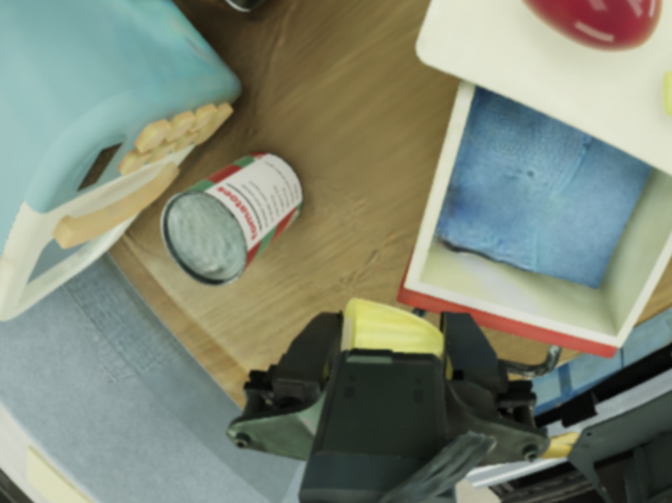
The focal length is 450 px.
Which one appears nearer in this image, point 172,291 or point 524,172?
point 524,172

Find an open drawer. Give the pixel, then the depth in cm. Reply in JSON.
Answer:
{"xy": [566, 310], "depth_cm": 19.8}

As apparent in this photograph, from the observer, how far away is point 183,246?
9.90 inches

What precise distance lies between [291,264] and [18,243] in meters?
0.188

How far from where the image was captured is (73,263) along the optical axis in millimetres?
323

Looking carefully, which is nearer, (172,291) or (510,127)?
(510,127)

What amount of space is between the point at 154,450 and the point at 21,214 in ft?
1.025

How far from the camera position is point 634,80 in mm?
123

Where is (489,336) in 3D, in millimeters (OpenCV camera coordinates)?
(107, 61, 305)

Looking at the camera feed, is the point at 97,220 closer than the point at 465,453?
No

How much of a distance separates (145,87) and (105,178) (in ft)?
0.187

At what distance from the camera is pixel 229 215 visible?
230 millimetres

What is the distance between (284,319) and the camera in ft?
1.168

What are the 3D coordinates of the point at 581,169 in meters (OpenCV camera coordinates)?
(0.118, -0.038, 0.193)

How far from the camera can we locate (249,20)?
0.257 m

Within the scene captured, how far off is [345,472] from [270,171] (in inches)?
8.50

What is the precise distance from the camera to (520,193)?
0.712 ft

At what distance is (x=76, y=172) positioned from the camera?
0.176 meters
